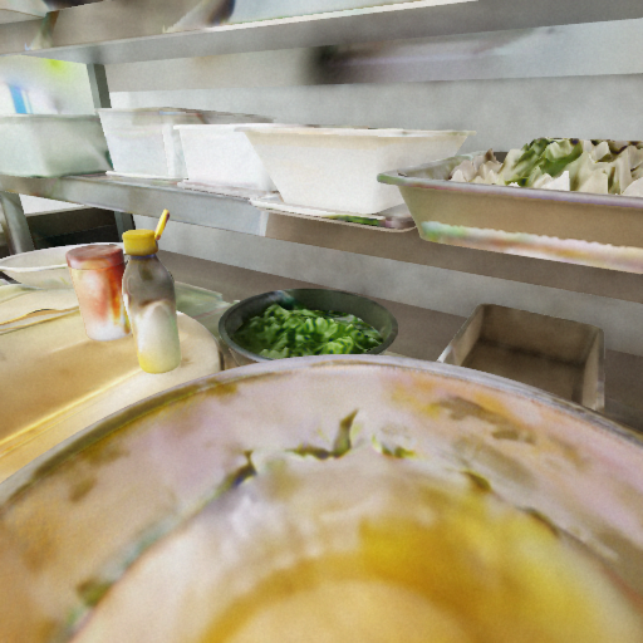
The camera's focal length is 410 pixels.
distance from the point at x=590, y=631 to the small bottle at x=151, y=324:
42.8 cm
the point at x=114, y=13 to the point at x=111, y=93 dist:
60.3 cm
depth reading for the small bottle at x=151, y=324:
43.2 cm
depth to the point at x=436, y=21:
49.1 cm
